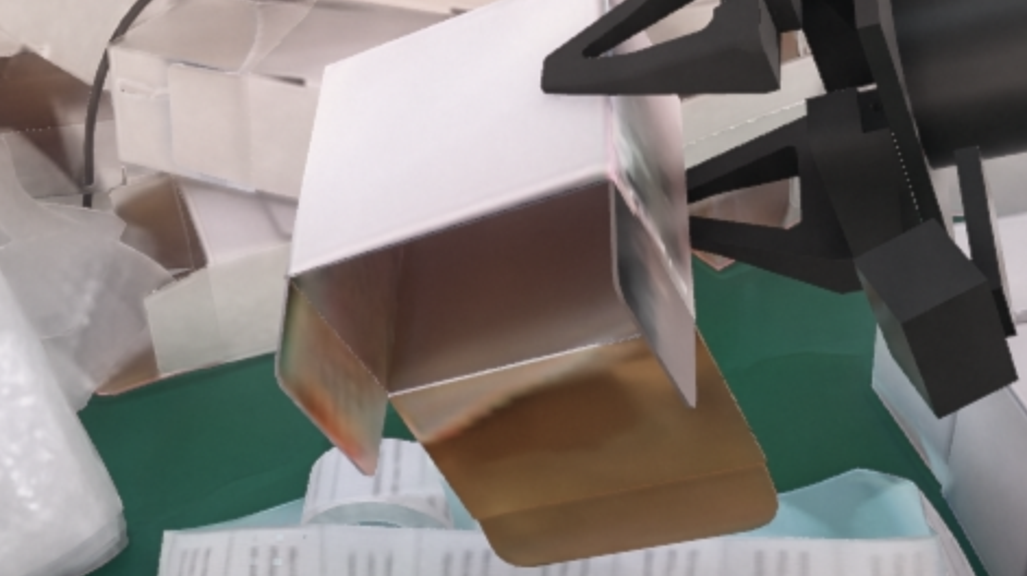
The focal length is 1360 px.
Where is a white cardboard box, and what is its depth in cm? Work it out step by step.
Location: (539, 271)
Endpoints: (426, 28), (557, 562)
Size in the image = √((557 - 426)² + (562 - 28)²) = 550 px
True size ≈ 19.9 cm
Depth = focal length × true size / size in the image = 1360 × 19.9 / 550 = 49.2 cm
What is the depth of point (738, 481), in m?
0.46
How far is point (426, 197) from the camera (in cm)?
41.7
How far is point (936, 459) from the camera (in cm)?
65.1
